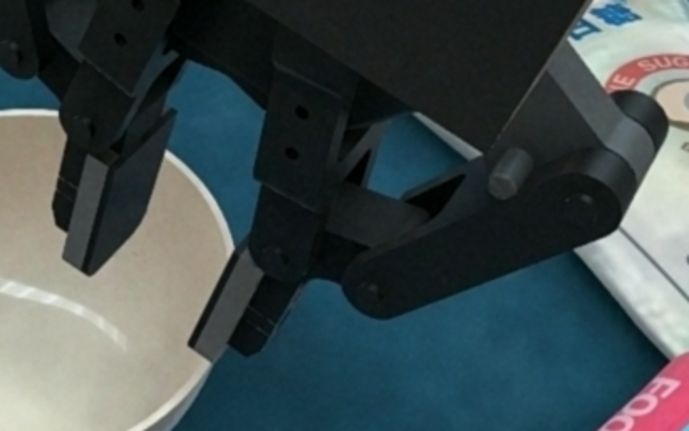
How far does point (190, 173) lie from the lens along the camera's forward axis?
366 mm

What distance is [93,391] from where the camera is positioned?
1.252ft

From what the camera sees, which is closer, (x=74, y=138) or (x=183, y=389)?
(x=74, y=138)

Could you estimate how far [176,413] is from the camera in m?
0.33

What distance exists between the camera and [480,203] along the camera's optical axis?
0.666ft

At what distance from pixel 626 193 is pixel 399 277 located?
4.5cm

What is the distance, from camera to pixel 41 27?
0.743ft

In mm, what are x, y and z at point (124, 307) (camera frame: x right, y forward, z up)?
(-69, 394, -29)

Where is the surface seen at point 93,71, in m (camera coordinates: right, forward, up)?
(-0.045, 0.223, 0.026)

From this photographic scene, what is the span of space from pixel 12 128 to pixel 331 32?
286mm

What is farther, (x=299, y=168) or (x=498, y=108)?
(x=299, y=168)

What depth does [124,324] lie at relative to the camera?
393 mm

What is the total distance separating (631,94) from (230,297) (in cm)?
8.7

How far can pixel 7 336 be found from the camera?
0.39 meters

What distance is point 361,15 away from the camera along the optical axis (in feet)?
0.34

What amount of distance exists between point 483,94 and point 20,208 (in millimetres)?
311
